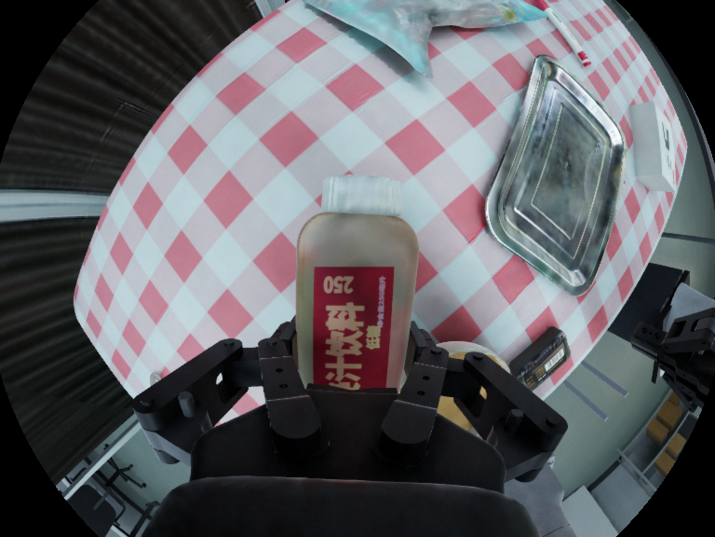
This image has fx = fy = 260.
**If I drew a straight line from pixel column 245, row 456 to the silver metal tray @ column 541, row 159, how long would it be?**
Somewhere around 30.9 centimeters.

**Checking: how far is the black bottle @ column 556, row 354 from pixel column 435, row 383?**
24.1 centimeters

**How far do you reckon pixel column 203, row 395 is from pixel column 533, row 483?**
Best guess: 43.9 centimeters.

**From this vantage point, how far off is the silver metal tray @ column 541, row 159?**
I'd say 20.1 centimeters.

